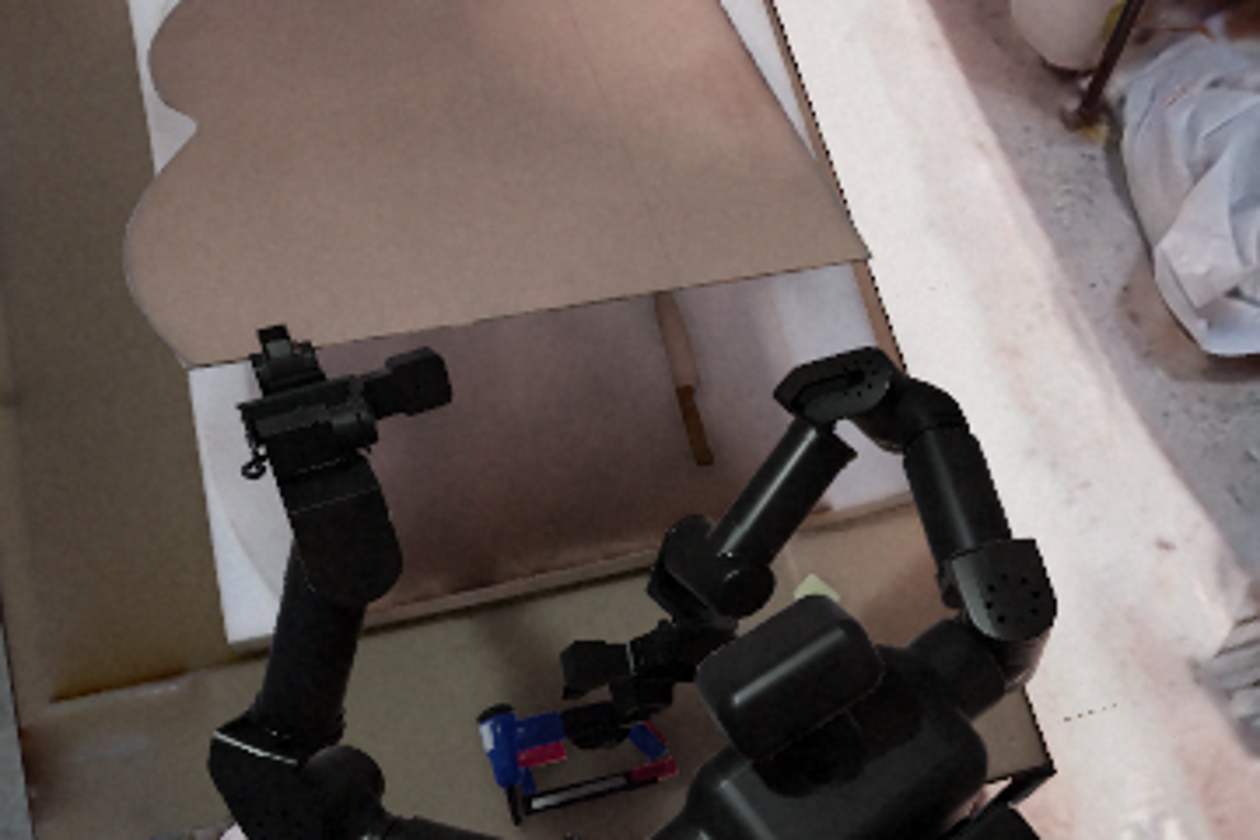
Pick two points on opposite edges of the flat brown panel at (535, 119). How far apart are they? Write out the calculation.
True size: about 73.5 cm
Edges: (151, 182), (769, 81)
Apparent size = sqrt((769 - 151)^2 + (182 - 81)^2) = 626 px
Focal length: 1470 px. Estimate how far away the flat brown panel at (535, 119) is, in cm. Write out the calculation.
Depth = focal length * true size / apparent size = 1470 * 73.5 / 626 = 172.6 cm
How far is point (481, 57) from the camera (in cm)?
189.7
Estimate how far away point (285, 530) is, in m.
1.843
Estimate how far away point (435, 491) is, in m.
1.884
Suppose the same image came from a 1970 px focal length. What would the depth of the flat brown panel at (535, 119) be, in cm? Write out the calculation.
Depth = focal length * true size / apparent size = 1970 * 73.5 / 626 = 231.3 cm
